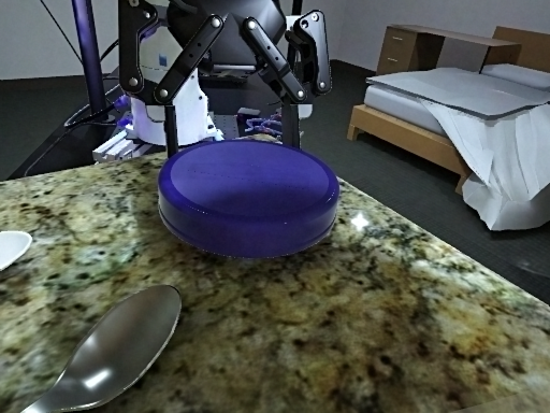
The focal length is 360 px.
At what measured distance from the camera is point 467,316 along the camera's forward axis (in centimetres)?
18.8

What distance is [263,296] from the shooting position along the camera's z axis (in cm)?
18.7

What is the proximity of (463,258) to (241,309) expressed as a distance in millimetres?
146

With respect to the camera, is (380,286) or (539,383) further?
(380,286)

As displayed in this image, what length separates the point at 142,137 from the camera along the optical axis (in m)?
0.72

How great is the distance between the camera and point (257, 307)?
181mm

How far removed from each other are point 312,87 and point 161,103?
11.1cm

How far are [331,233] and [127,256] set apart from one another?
0.411 ft

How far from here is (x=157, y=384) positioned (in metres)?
0.14

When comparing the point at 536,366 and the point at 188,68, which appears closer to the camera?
the point at 536,366

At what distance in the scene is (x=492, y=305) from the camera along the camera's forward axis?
0.643 ft

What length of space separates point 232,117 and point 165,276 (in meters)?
0.88

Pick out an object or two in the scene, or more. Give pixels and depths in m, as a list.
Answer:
- metal spoon (95, 364): 0.145 m

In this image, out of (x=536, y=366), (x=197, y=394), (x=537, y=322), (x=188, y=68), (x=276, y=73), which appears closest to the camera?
(x=197, y=394)

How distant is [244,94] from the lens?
1.28m

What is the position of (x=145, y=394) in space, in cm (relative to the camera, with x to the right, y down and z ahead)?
(-5.0, 7.2, 14.0)

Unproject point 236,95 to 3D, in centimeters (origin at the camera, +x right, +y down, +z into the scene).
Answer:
(-13.3, -38.7, 125.7)

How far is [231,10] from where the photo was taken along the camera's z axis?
245mm
